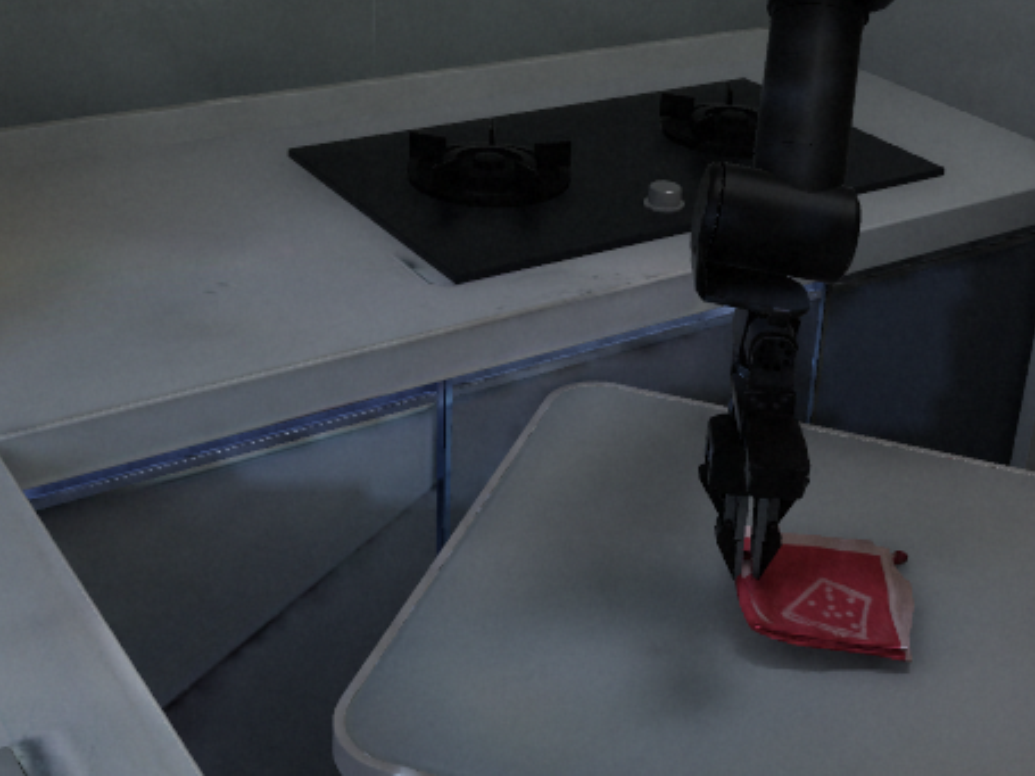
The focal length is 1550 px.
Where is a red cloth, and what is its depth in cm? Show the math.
Pixel: (801, 608)
Opposite edges: (734, 578), (914, 604)
Size in pixels = √((914 − 734)² + (604 − 578)²) = 182 px
Physical size ≈ 16.0 cm
Depth = focal length × physical size / size in pixels = 1550 × 16.0 / 182 = 136.3 cm
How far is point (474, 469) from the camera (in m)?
1.622
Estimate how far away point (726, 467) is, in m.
1.256
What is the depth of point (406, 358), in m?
1.499
